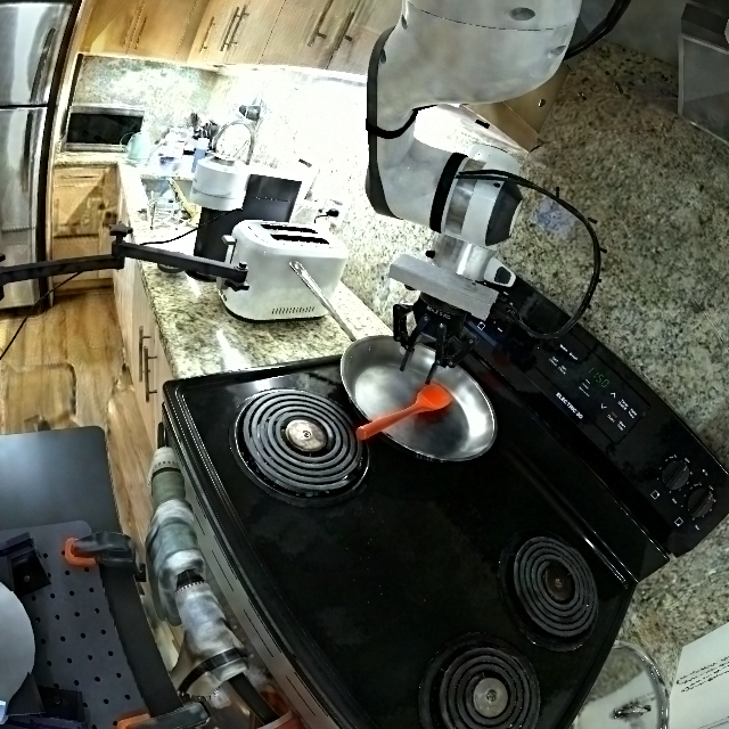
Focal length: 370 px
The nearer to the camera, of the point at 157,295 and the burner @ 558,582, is the burner @ 558,582.
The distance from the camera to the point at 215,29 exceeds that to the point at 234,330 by 38.5 cm.
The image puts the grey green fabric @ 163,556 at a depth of 38.6 cm.
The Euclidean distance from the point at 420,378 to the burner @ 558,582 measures 47.5 cm.
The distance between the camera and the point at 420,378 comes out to 76.6 cm.
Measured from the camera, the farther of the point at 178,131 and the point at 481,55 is the point at 178,131.
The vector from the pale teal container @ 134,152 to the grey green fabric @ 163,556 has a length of 205.5 cm.
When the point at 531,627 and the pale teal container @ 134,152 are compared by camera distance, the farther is the pale teal container @ 134,152.
